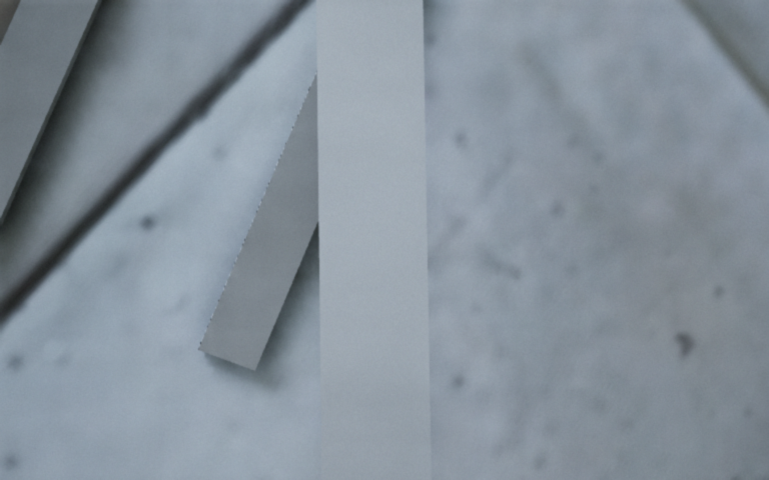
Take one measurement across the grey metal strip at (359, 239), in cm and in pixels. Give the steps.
True size ≈ 1.2 cm
Endpoints: (319, 240), (427, 239)
Apparent size = √((427 - 319)² + (240 - 239)²) = 108 px
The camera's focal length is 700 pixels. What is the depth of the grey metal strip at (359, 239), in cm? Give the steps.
Depth = focal length × true size / apparent size = 700 × 1.2 / 108 = 7.8 cm
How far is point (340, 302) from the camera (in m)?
0.07
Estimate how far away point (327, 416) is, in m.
0.07
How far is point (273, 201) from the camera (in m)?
0.13
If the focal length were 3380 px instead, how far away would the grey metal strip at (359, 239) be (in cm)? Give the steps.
Depth = focal length × true size / apparent size = 3380 × 1.2 / 108 = 37.6 cm
